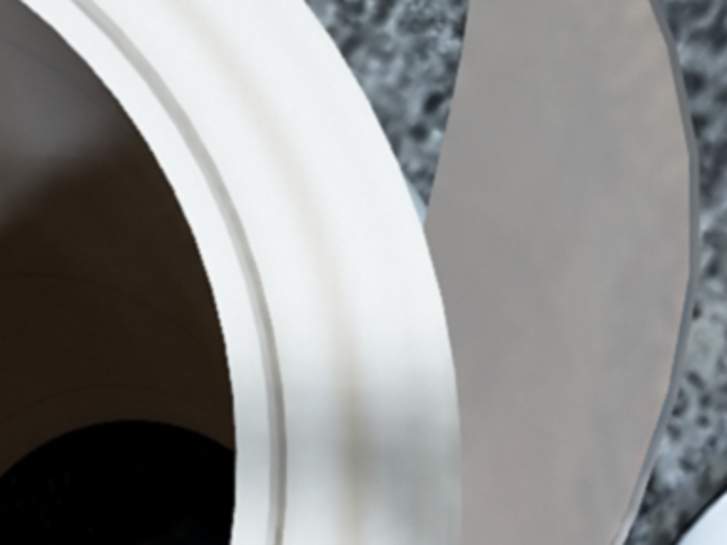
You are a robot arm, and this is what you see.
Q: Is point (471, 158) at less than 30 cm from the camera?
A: Yes
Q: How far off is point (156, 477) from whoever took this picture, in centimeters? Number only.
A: 34.1
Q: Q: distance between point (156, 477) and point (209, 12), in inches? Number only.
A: 9.9
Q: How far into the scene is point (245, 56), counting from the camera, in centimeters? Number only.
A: 9.9
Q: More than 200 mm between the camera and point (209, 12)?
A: No
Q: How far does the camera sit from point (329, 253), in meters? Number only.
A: 0.096
